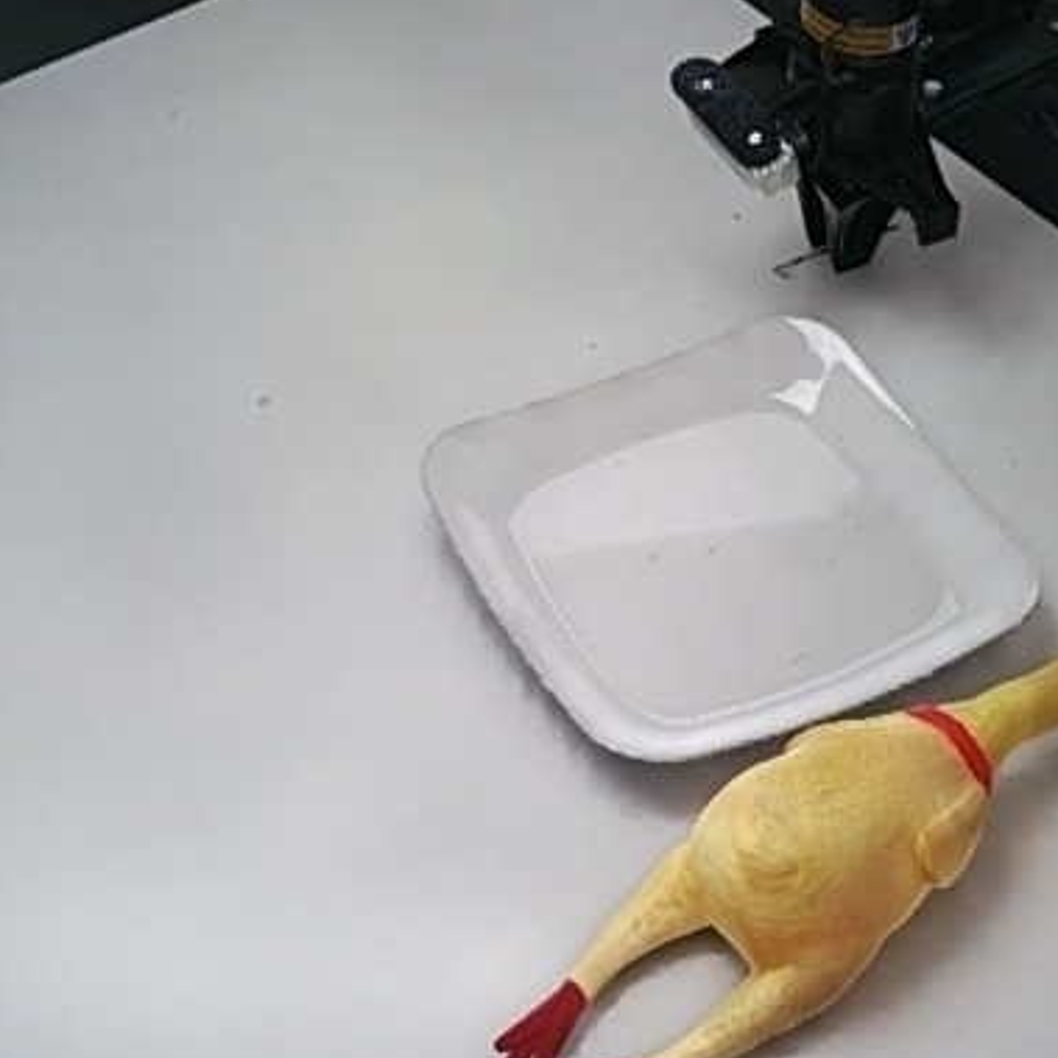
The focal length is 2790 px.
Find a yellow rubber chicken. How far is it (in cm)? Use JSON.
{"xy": [844, 819], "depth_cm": 108.5}
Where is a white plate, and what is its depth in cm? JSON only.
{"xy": [598, 523], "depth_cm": 129.2}
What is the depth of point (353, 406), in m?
1.356
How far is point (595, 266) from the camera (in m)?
1.433
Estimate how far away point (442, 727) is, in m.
1.211
